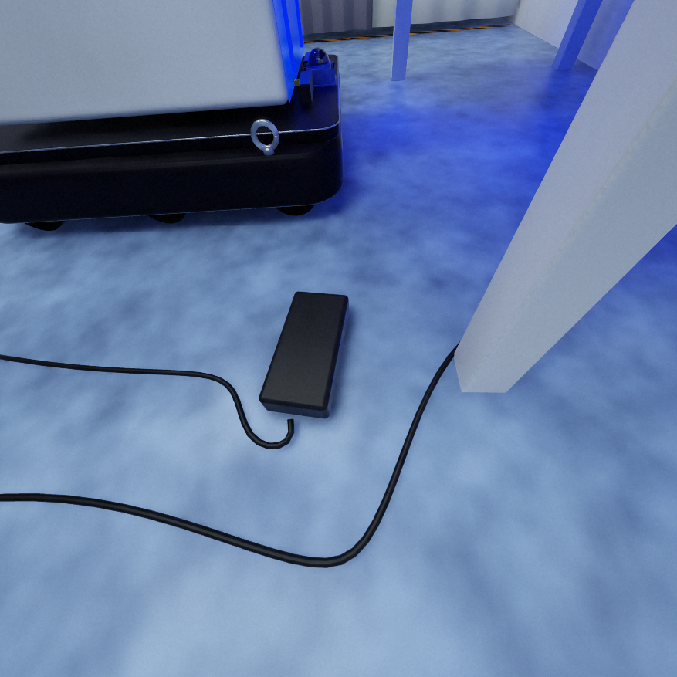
Between point x=164, y=353 and the black rectangular block at x=296, y=356, the one that lies farther from the camera is point x=164, y=353.
The camera depth at point x=654, y=579 is 22.6 centimetres.
Of point x=110, y=566 and point x=495, y=80, the one with the larger depth is point x=495, y=80.
The distance from point x=164, y=353 to the black rectangular block at x=296, y=356 is 19.3 centimetres.
